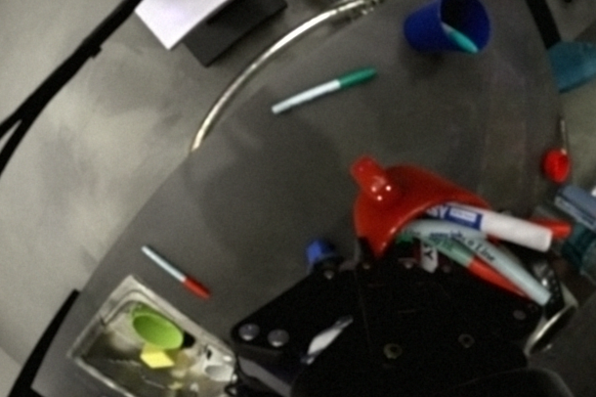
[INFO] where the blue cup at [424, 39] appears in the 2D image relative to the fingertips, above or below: above
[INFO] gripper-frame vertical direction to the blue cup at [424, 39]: up
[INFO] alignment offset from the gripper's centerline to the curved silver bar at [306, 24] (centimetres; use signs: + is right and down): (-4.8, -24.5)
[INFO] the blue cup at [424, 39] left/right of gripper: right
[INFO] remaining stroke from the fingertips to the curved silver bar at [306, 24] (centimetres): 28.6
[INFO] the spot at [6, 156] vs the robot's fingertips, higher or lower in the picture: higher
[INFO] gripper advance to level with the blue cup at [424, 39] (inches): 6.2
